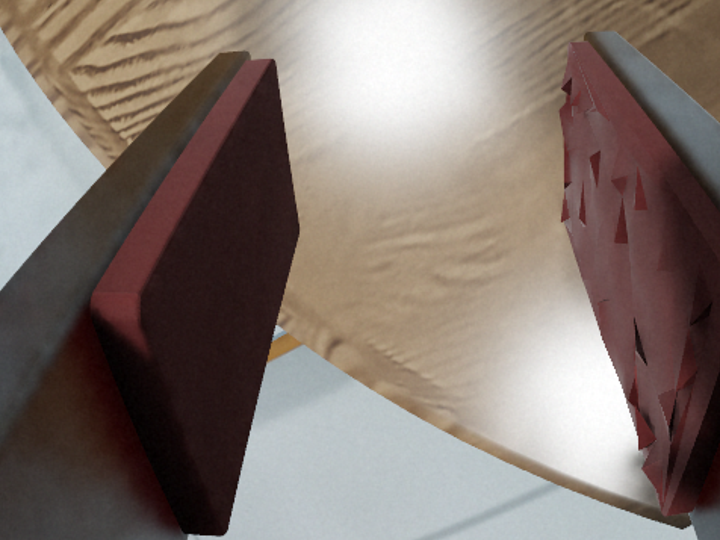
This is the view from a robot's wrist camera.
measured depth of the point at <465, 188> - 20.4 cm.
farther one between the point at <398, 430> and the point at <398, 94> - The point at <398, 430>.
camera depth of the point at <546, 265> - 20.0 cm.
